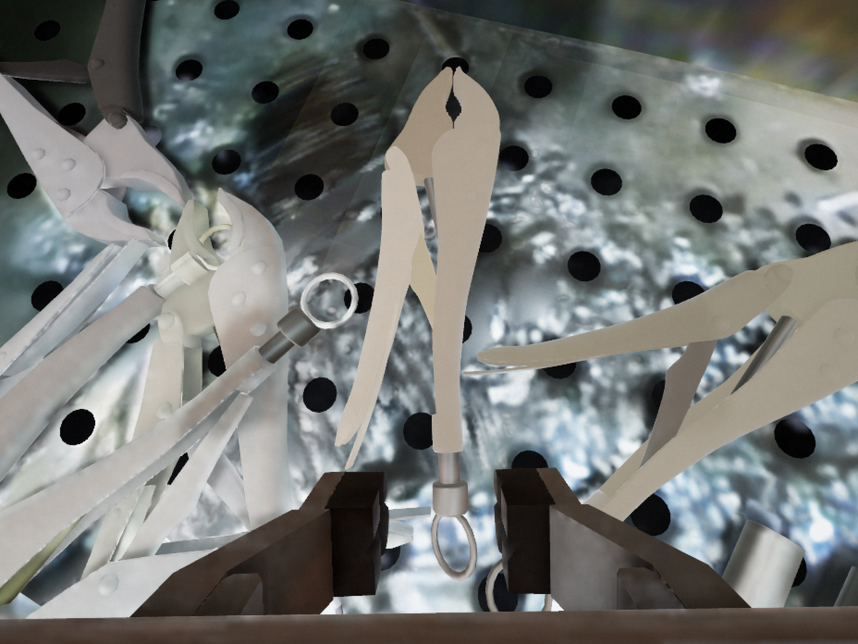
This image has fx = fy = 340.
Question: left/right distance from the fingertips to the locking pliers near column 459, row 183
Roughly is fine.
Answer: Right by 0.01 metres

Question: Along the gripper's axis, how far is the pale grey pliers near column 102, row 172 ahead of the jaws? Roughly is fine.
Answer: About 0.09 metres

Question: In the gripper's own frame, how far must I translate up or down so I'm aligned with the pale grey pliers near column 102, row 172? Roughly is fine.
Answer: Up by 0.11 metres

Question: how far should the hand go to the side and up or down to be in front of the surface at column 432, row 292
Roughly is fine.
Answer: Left by 0.00 metres; up by 0.05 metres

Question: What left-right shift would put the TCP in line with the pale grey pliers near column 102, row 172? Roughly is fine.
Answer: Left by 0.17 metres

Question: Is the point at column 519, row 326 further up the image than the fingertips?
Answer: Yes

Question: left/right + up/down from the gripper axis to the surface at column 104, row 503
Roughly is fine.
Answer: Left by 0.13 metres; down by 0.03 metres

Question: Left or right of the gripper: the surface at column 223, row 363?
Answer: Left

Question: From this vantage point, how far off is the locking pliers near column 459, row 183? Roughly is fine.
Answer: About 0.17 metres

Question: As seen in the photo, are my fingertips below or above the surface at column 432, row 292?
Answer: Below

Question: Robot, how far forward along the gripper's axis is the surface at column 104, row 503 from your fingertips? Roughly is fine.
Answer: About 0.05 metres

